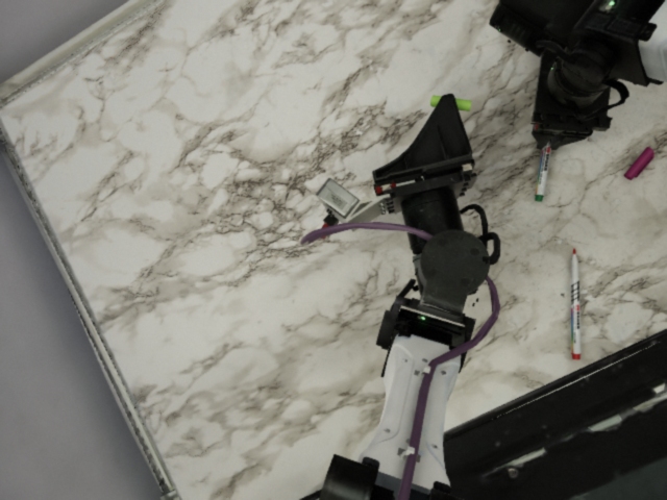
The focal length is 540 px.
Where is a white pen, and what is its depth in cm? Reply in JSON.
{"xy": [574, 264], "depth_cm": 67.0}
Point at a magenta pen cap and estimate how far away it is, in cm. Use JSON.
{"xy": [642, 160], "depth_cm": 65.4}
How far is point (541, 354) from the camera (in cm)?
68.5
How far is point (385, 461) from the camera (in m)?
0.35
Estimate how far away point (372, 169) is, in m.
0.72
